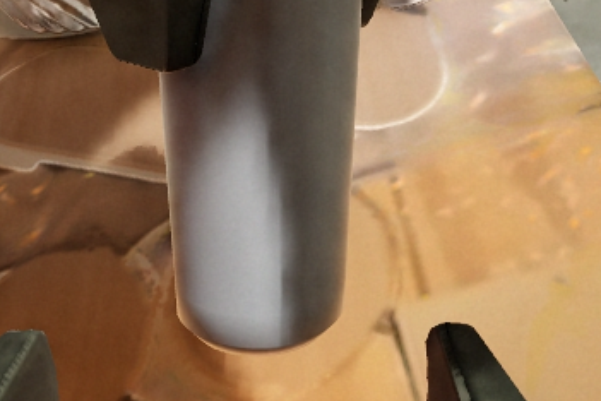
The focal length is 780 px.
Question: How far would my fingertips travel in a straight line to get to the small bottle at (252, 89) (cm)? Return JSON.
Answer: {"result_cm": 3.4}

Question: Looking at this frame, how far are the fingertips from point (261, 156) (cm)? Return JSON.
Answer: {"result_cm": 2.5}

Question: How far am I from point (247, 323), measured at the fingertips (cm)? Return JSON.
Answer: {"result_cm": 0.9}

